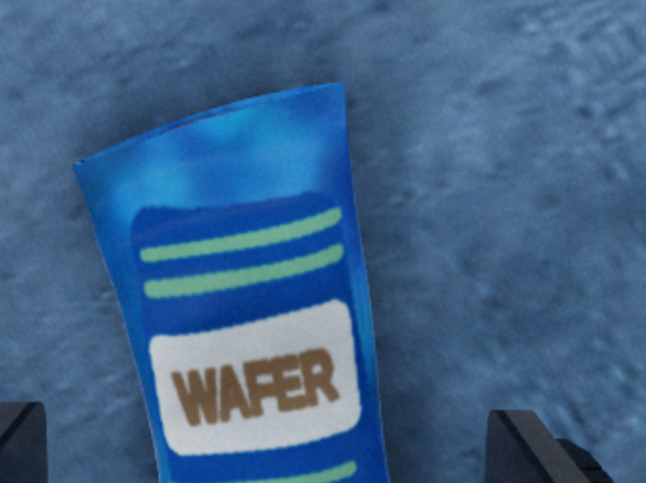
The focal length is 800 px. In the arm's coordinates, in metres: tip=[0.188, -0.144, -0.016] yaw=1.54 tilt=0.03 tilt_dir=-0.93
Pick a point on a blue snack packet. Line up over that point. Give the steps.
Blue snack packet: pixel (264, 408)
Where the gripper would land: (270, 385)
Error right in the picture ≈ -0.002 m
Error up in the picture ≈ -0.006 m
Picture right, in the arm's axes = (cos(yaw), sin(yaw)) = (cos(1.54), sin(1.54)) = (0.031, 1.000)
Picture up, in the arm's axes = (-sin(yaw), cos(yaw)) = (-1.000, 0.031)
Move = error right × picture right + error up × picture up = -0.002 × (0.031, 1.000) + (-0.006) × (-1.000, 0.031) = (0.006, -0.002) m
Target = tip + move = (0.188, -0.144) + (0.006, -0.002) = (0.194, -0.146) m
Distance to move = √(0.006² + (-0.002)²) = 0.006 m
Lined up before moving (within 0.02 m)? 0.006 < 0.02, so yes
